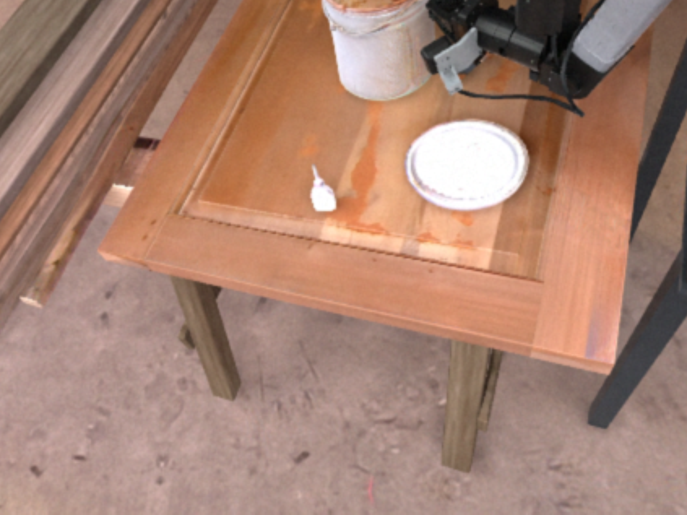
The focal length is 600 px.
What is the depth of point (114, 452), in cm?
170.7
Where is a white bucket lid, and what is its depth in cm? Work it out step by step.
Pixel: (440, 163)
Endpoints: (404, 164), (527, 164)
Apparent span = 527 − 404 = 123 px
Real span ≈ 18.6 cm
Depth = focal length × real span ÷ apparent span = 600 × 18.6 ÷ 123 = 90.7 cm
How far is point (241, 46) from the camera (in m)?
1.247
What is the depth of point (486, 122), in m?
0.987
